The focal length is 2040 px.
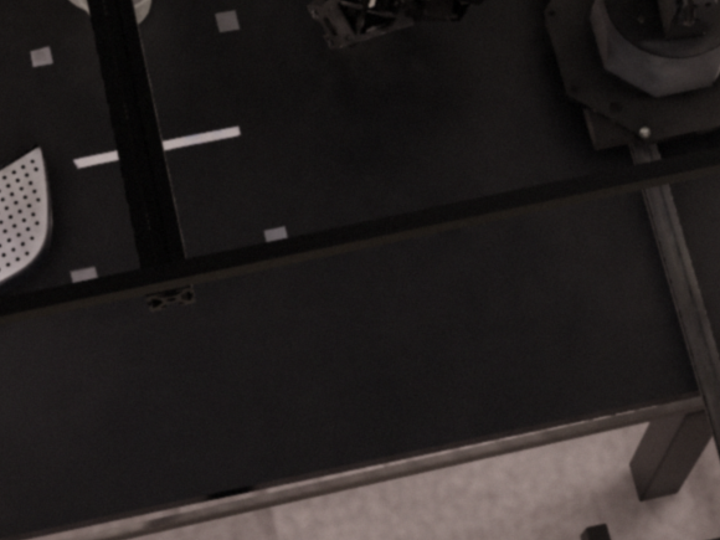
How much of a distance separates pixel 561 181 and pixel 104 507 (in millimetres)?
913

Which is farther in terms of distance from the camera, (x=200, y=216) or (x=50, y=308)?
(x=200, y=216)

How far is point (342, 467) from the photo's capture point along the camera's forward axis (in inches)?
67.90

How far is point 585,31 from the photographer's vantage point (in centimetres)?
181.4

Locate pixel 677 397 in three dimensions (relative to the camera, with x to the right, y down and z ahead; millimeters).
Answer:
(273, 110, 1750)

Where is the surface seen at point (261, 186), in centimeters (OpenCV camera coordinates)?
(-8.7, -7.3, 180.6)

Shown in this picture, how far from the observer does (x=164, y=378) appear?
1747 mm

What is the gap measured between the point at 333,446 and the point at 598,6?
44.4 cm

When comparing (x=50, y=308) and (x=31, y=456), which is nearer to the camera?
(x=50, y=308)

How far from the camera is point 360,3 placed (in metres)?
1.744

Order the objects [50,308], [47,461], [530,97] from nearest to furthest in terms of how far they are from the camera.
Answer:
[50,308]
[47,461]
[530,97]

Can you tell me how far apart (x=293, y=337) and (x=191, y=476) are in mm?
148

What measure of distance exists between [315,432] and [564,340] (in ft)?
0.748

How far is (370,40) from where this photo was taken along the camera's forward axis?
1855 mm

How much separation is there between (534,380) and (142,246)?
0.905m

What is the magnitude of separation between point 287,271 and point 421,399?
6.43 inches

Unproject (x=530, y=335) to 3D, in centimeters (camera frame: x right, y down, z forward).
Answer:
(14.7, 5.7, 175.9)

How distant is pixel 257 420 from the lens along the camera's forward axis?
5.689 ft

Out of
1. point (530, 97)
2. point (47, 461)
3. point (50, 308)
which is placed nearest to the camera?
point (50, 308)

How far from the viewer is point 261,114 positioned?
183.0 cm

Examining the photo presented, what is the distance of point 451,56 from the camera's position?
184.9 centimetres

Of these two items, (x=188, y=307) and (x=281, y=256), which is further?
(x=188, y=307)

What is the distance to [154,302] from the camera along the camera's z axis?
0.888m
